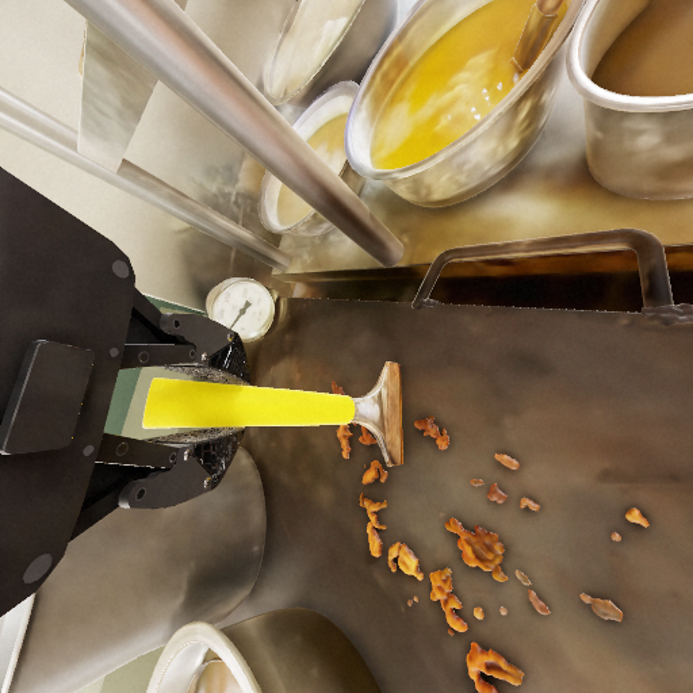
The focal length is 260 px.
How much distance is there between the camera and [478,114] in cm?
24.5

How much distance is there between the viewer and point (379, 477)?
0.891 ft

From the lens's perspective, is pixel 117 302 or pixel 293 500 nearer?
pixel 117 302

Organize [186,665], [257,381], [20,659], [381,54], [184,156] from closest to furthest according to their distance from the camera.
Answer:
[20,659], [186,665], [381,54], [257,381], [184,156]

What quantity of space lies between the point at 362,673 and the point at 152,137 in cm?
79.6

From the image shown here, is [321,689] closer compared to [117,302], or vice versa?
[117,302]

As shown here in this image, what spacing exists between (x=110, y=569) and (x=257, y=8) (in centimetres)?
99.6

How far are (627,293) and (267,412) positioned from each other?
0.320 metres

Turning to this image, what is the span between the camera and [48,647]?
207mm

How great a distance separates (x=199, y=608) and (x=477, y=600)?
304mm

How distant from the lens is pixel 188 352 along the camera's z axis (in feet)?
0.374

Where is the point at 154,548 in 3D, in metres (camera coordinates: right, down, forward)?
(-0.201, 0.212, 0.270)

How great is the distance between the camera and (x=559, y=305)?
257 mm

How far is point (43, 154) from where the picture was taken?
0.383m

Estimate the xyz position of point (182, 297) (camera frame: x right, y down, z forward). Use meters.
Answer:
(-0.343, -0.103, 0.539)

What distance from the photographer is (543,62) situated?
0.180 m

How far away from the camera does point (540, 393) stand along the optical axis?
20.1 centimetres
